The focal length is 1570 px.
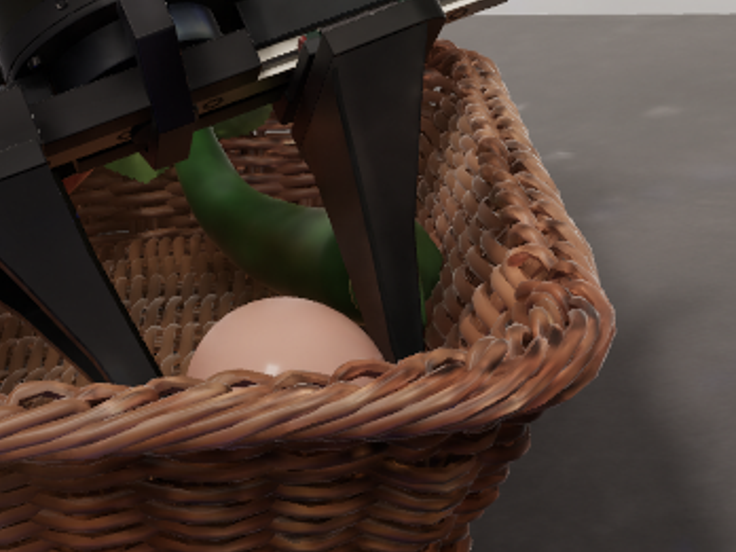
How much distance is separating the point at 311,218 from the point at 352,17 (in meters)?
0.09

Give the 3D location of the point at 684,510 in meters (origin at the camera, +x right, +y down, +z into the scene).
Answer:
(0.067, 0.050, 0.343)

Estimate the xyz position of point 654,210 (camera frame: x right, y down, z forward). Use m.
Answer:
(0.096, -0.022, 0.539)

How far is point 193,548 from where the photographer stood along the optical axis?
0.29m

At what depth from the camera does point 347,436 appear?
0.848 ft

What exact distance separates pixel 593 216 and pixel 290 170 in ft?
0.34

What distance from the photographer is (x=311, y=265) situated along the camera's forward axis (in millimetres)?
403

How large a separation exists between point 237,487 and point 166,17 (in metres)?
0.10

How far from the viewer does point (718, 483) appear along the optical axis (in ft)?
1.16

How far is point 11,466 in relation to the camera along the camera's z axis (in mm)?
275

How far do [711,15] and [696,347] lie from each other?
0.45 meters

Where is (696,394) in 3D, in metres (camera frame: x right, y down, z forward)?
(0.081, 0.029, 0.398)

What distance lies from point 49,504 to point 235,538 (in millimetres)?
35

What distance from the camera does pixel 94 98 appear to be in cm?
31.8

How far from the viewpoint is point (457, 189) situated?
16.39 inches

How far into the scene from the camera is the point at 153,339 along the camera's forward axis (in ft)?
1.39

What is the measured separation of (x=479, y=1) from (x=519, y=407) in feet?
0.41

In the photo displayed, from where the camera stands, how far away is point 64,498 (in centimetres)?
28.1
